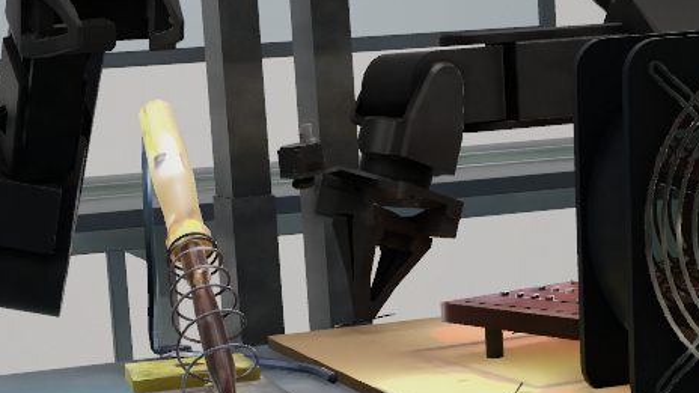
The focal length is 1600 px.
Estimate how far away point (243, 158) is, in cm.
157.9
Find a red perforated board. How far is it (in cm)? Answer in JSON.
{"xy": [553, 306], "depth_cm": 101.0}
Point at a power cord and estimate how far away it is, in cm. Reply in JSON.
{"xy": [149, 259], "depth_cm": 117.6}
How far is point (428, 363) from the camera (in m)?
1.061
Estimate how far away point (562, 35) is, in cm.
125.4
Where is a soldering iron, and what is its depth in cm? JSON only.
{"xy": [169, 142], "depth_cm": 103.5}
